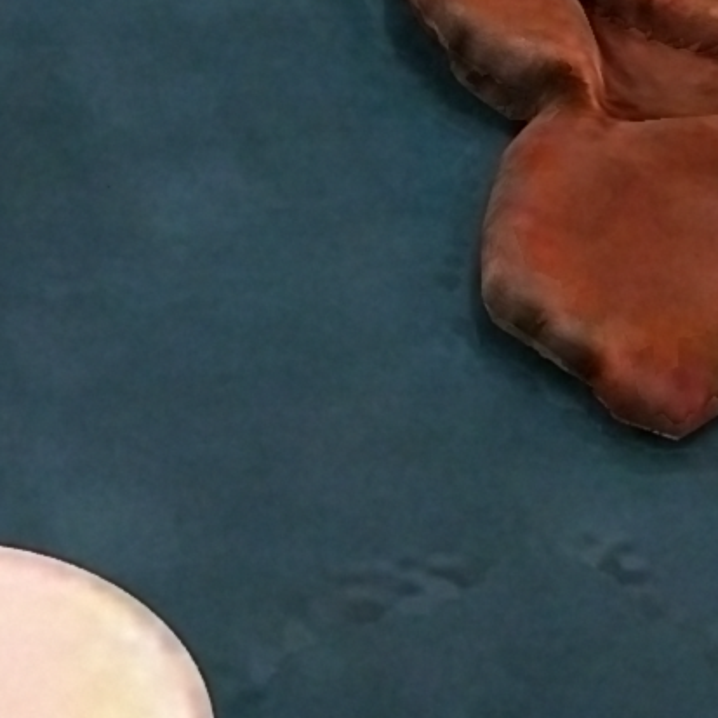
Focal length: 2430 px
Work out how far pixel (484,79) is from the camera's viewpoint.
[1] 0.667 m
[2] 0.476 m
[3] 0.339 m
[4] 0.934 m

[2]

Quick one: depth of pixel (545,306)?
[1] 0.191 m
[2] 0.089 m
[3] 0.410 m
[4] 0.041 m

[3]

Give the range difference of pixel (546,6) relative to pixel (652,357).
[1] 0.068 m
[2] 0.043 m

[1]

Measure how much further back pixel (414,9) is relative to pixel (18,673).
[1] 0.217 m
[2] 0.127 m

[1]

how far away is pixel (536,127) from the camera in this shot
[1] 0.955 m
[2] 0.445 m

[2]

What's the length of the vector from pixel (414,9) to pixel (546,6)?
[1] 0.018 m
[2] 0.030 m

[2]

